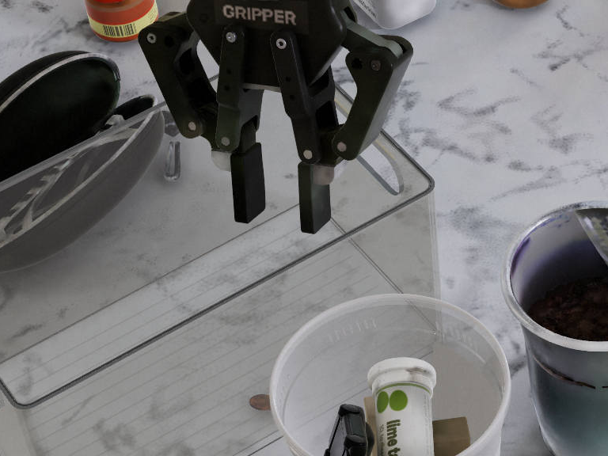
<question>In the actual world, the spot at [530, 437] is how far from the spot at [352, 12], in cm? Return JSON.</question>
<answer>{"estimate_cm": 28.5}</answer>
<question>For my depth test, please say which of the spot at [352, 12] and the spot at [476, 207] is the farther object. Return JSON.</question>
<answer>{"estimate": "spot at [476, 207]"}</answer>
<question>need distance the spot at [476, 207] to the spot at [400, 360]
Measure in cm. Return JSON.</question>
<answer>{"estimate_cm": 24.1}</answer>
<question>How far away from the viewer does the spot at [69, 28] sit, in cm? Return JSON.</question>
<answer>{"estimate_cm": 146.5}</answer>
